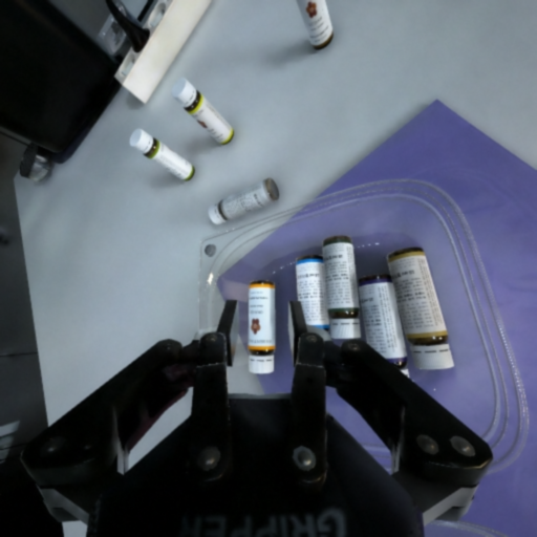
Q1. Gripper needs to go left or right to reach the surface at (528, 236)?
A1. right

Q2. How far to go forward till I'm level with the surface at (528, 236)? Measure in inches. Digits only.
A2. 0.5

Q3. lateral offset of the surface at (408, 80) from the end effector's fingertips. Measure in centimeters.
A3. right by 12.5

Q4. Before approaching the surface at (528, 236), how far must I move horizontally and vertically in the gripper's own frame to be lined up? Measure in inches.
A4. right by 6.7, up by 1.9

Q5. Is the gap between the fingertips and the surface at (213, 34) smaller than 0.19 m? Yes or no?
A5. No

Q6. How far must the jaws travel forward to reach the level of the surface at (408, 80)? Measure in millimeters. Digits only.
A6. 119

